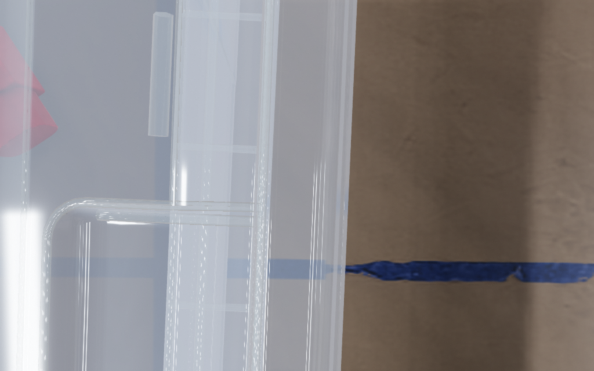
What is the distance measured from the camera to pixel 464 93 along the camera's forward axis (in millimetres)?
275

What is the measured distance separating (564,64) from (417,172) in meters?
0.092

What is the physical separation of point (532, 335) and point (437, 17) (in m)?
0.168

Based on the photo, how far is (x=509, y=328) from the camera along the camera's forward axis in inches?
10.94

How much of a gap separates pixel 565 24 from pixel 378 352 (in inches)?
7.49

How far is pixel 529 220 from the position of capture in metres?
0.276

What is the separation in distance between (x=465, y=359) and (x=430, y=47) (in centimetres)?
15.9

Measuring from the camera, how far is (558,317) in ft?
0.911

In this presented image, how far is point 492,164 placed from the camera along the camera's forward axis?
276 millimetres

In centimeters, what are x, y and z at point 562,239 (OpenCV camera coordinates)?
(13.4, 2.7, 27.7)

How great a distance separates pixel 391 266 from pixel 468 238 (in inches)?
1.65

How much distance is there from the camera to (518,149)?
10.85 inches

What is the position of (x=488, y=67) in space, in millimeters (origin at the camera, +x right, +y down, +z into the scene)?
(96, -59, 274)

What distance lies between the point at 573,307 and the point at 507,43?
0.453ft

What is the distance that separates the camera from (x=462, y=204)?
0.906 feet

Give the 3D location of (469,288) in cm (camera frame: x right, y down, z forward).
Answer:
(8.8, 5.2, 27.7)

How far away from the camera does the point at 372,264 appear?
0.277 meters

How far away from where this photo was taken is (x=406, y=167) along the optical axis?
0.276 m
